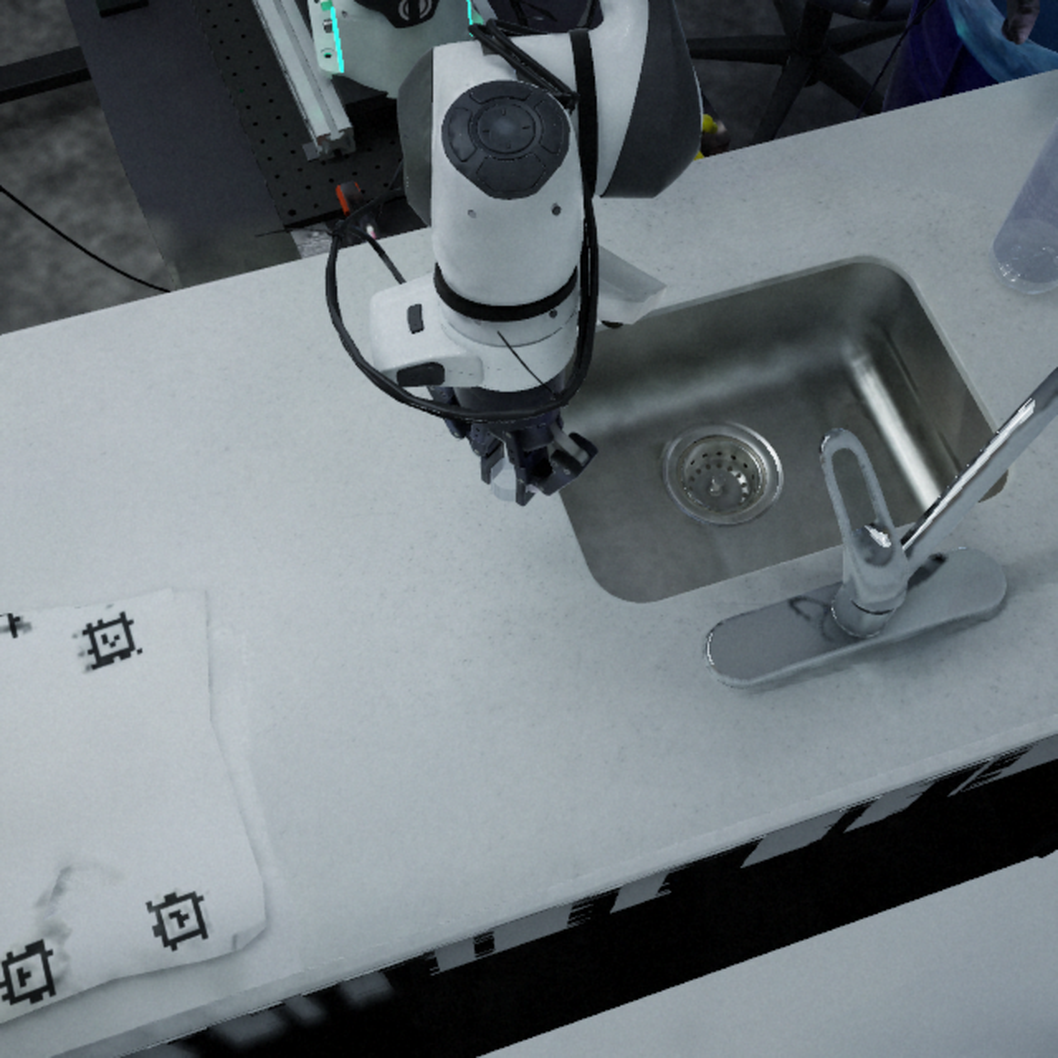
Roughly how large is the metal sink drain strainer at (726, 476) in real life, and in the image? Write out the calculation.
Actual size ≈ 7.9 cm
Edges: (681, 476), (762, 476)
Apparent size = 762 - 681 = 81 px
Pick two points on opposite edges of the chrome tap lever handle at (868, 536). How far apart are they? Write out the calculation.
Actual size ≈ 13.5 cm
Edges: (849, 431), (882, 611)
Apparent size = sqrt((882 - 849)^2 + (611 - 431)^2) = 183 px
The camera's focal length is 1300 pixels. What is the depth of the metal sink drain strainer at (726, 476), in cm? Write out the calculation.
Distance from the camera = focal length * actual size / apparent size = 1300 * 7.9 / 81 = 126.8 cm
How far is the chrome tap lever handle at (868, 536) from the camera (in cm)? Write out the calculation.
Distance from the camera = focal length * actual size / apparent size = 1300 * 13.5 / 183 = 95.9 cm
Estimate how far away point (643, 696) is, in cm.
100.3
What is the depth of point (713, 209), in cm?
121.6
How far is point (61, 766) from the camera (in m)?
0.968
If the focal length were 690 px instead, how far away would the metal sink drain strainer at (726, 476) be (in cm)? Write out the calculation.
Distance from the camera = focal length * actual size / apparent size = 690 * 7.9 / 81 = 67.3 cm
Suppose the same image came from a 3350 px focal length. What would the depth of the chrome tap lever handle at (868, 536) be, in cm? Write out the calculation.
Distance from the camera = focal length * actual size / apparent size = 3350 * 13.5 / 183 = 247.1 cm
